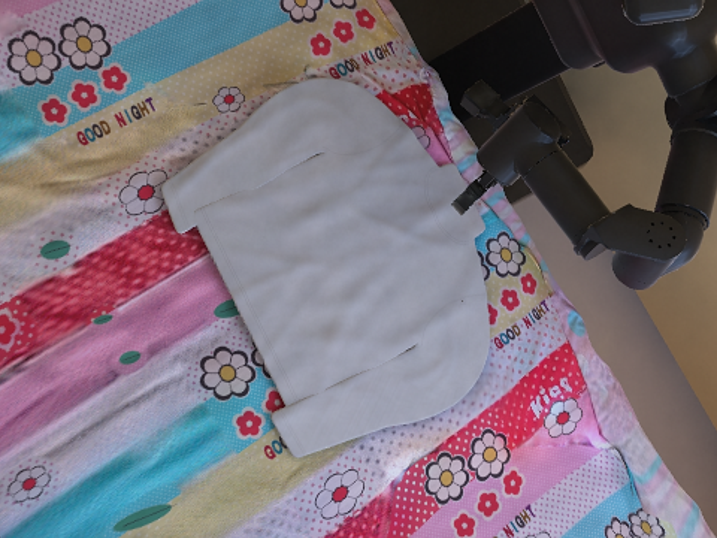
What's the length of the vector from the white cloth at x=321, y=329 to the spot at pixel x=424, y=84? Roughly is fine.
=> Around 0.5 m.
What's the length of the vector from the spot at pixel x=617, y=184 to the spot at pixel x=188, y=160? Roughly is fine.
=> Around 1.3 m.
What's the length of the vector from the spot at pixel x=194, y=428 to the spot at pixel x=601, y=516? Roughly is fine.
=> Around 0.8 m.
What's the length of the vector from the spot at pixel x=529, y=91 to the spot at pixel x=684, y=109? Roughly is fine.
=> Around 0.9 m.
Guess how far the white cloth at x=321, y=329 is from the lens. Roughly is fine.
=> Around 2.2 m.
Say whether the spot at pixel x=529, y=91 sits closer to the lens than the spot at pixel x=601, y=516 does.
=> No.
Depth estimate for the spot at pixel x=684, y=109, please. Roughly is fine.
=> Around 2.1 m.
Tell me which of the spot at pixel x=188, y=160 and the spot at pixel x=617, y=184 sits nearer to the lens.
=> The spot at pixel x=188, y=160.
